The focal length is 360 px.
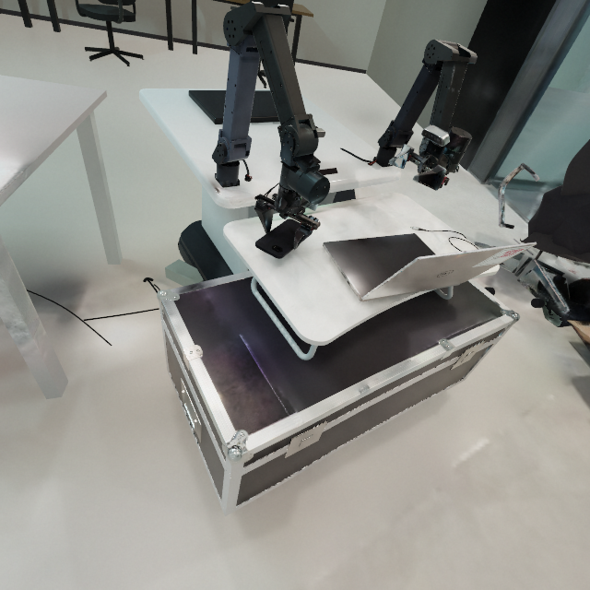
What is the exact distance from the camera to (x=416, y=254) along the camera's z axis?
3.390 ft

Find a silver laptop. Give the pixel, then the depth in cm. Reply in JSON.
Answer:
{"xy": [395, 265], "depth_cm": 97.7}

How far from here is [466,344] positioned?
1.121m

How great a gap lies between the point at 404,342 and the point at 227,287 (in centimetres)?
54.7

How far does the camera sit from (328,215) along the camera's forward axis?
1143 mm

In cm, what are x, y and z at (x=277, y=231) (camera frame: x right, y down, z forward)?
(-4.6, -16.2, 93.4)

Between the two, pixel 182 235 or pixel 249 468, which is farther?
pixel 182 235

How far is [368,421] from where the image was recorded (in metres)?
1.147

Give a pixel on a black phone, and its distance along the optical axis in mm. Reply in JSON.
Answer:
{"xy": [277, 242], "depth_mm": 900}

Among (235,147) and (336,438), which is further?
(336,438)

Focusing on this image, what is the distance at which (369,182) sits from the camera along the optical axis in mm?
1232

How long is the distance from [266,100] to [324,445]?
4.307 feet

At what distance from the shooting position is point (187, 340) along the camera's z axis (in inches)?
36.64

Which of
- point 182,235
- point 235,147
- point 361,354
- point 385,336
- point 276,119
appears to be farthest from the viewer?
point 182,235

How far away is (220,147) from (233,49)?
21.4cm

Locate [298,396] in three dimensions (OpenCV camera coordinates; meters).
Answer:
(0.008, 0.243, 0.870)

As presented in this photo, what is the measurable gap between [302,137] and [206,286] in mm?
540

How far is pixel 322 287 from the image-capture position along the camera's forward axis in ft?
2.923

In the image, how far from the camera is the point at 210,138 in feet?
3.928
